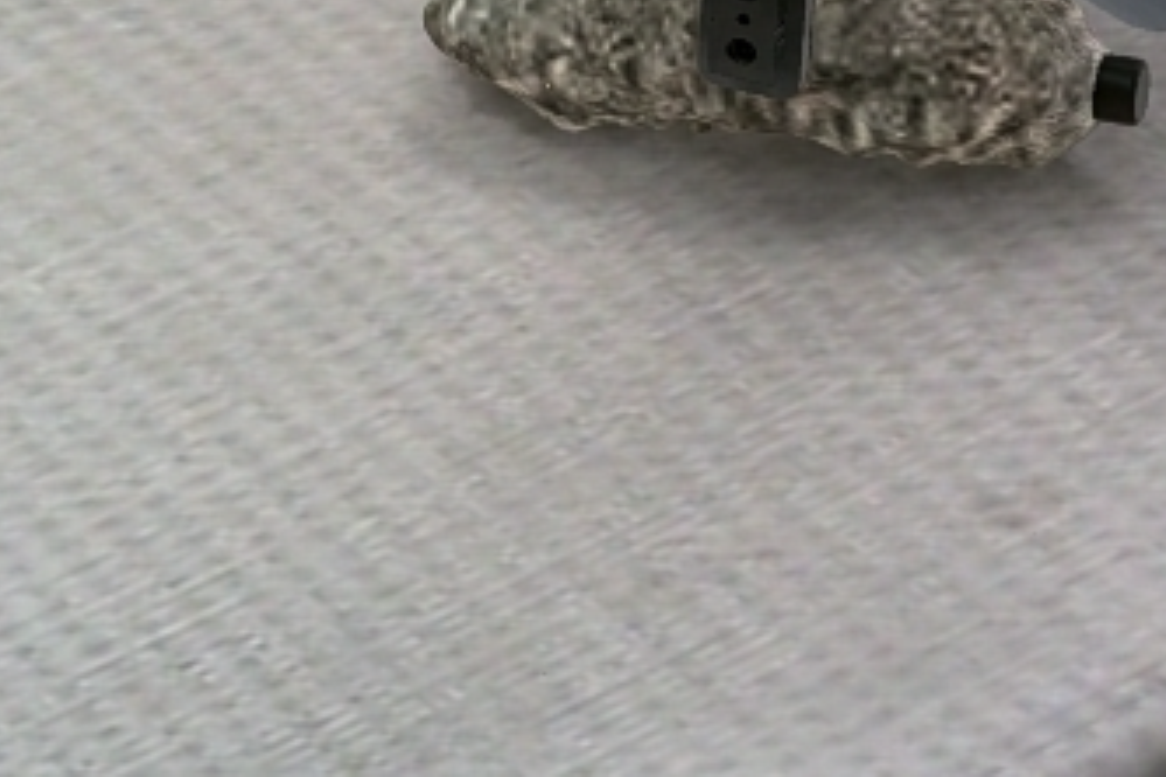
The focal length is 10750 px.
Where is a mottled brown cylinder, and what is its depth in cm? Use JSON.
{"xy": [572, 29], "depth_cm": 223.9}
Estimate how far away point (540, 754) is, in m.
2.081
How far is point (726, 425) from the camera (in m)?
2.169
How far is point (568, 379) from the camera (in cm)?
218.5
